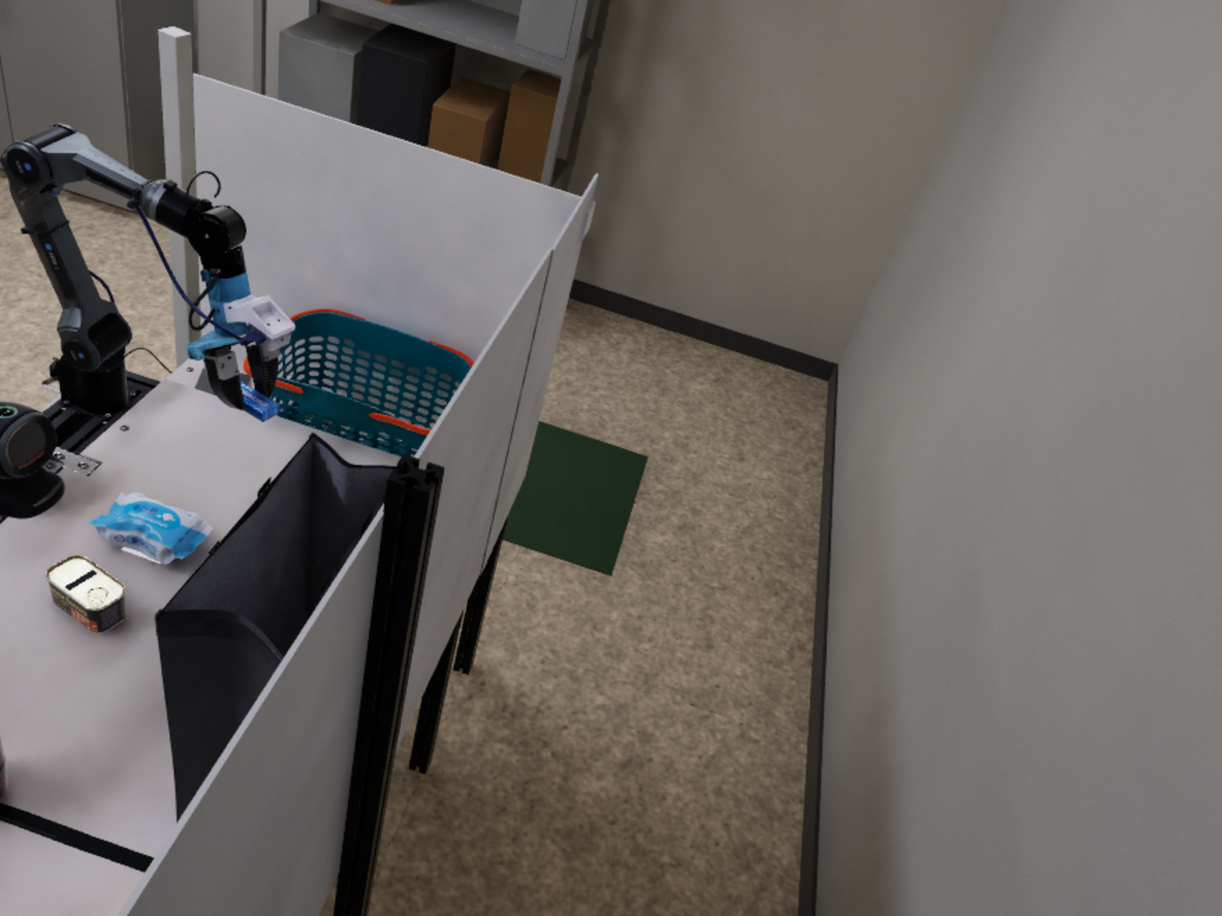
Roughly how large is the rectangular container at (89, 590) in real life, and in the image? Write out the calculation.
Physical size ≈ 11.0 cm
Edge pixels: (52, 566), (122, 619)
Apparent size = √((122 - 52)² + (619 - 566)²) = 88 px
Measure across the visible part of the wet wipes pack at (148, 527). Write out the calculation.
Physical size ≈ 7.4 cm
Edge pixels: (140, 552), (159, 501)
Apparent size = √((159 - 140)² + (552 - 501)²) = 54 px
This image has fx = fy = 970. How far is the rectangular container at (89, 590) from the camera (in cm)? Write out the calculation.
Depth = focal length · physical size / apparent size = 970 · 11.0 / 88 = 121.2 cm
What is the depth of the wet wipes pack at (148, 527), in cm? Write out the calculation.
Depth = focal length · physical size / apparent size = 970 · 7.4 / 54 = 132.9 cm
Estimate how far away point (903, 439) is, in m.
2.490
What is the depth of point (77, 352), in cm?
146.6
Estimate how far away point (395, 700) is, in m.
1.040
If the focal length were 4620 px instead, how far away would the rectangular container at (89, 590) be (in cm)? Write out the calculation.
Depth = focal length · physical size / apparent size = 4620 · 11.0 / 88 = 577.5 cm
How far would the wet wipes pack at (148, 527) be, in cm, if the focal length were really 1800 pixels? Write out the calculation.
Depth = focal length · physical size / apparent size = 1800 · 7.4 / 54 = 246.7 cm
